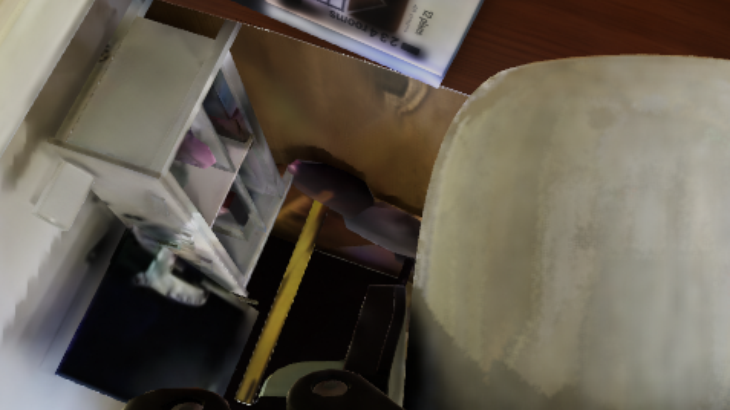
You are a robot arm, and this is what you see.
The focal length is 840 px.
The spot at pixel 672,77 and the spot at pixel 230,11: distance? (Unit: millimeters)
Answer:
Roughly 402 millimeters in a straight line.
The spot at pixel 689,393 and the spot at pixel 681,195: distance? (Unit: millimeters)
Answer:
Roughly 27 millimeters in a straight line.
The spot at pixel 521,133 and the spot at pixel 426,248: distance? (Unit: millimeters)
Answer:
Roughly 28 millimeters in a straight line.
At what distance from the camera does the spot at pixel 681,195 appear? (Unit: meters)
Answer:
Roughly 0.111 meters from the viewpoint.
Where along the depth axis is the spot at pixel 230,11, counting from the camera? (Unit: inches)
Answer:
The depth is 19.3 inches.
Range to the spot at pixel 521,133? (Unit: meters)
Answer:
Around 0.125 meters.
